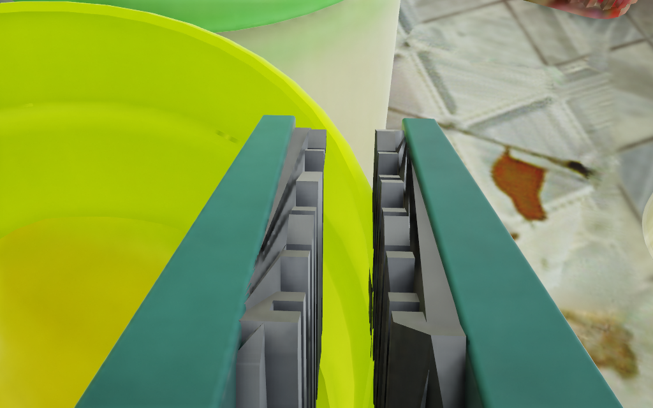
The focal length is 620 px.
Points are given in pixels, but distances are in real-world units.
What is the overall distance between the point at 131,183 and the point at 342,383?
0.07 m

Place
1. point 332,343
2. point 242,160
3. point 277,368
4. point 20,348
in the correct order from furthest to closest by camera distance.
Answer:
point 20,348 > point 332,343 > point 242,160 > point 277,368

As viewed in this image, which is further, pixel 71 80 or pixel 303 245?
pixel 71 80

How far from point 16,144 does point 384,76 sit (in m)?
0.12

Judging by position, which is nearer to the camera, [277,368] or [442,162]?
[277,368]

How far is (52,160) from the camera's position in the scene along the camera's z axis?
13.4 cm

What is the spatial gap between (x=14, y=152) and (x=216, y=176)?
0.04 m

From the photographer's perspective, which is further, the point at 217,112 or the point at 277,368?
the point at 217,112

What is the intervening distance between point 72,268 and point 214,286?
114mm

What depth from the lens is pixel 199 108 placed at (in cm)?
11.9

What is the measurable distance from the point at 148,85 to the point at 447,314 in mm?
97

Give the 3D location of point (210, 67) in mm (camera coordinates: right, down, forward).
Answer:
(-20, -24, 108)

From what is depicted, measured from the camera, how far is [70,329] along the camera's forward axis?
13.8 centimetres

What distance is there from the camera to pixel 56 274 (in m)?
0.14

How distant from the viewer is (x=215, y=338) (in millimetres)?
35

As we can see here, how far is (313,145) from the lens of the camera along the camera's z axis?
69 mm

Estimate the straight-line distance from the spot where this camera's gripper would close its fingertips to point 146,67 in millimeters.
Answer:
58

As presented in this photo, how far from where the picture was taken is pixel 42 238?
143mm

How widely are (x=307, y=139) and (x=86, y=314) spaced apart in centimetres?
9.2

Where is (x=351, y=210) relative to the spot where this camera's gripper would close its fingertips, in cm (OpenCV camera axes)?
(0.1, 0.0, 1.0)

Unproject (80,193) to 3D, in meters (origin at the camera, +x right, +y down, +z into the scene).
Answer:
(-0.056, -0.002, 0.142)

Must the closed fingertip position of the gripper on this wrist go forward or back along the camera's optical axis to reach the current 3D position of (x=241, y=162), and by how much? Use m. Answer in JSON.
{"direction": "back", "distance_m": 0.020}

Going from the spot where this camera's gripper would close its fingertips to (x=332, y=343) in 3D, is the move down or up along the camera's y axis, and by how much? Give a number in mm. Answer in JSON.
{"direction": "down", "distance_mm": 25}

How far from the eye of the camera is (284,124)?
72 mm

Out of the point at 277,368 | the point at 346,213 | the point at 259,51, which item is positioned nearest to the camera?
the point at 277,368

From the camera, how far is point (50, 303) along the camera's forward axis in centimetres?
14.0

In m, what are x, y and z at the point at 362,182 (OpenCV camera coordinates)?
(0.005, -0.003, 0.080)
